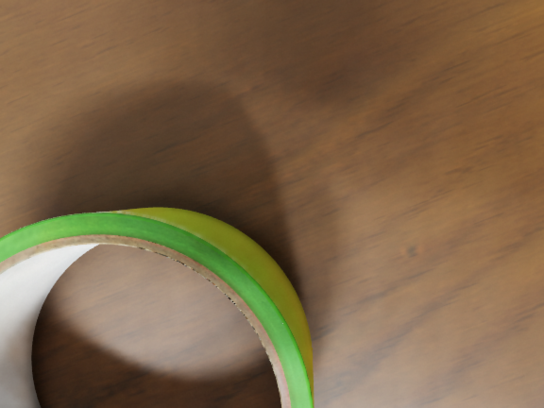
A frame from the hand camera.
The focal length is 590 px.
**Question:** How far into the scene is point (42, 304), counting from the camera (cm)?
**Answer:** About 17.4 cm.

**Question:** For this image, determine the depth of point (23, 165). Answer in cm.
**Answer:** About 17.4 cm.

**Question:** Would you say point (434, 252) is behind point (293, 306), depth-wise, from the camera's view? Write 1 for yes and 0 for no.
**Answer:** 1

